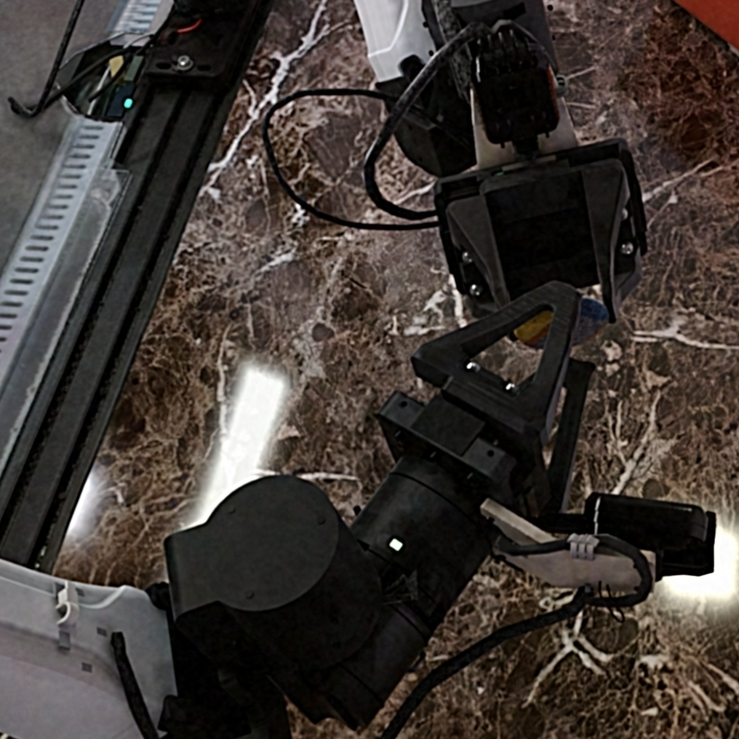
- For this image, determine the depth of the spot at column 71, row 711.
- The spot at column 71, row 711 appears at a camera distance of 53.3 centimeters.
- Check whether the spot at column 81, row 166 lies at a greater depth than the spot at column 426, row 399.
- yes
- Tell me the distance from the viewpoint to the spot at column 452, row 461.
- The distance from the camera to the spot at column 452, row 461 is 58.2 centimeters.
- depth from camera for the spot at column 6, row 68
- From the viewpoint of this photo, the spot at column 6, row 68 is 120.0 centimeters away.
- What distance separates the spot at column 564, row 679 from the camera?
- The depth of the spot at column 564, row 679 is 80.0 centimeters.
- How far into the scene is the spot at column 700, row 695, counting from the camera?
- The image puts the spot at column 700, row 695 at a depth of 78.3 centimeters.
- How far is the spot at column 71, row 711 away from the spot at column 700, row 695?
- The spot at column 71, row 711 and the spot at column 700, row 695 sit about 39.4 centimeters from each other.
- How distant is the spot at column 6, row 68 from the spot at column 452, row 461?
- From the spot at column 452, row 461 to the spot at column 6, row 68 it is 76.9 centimeters.
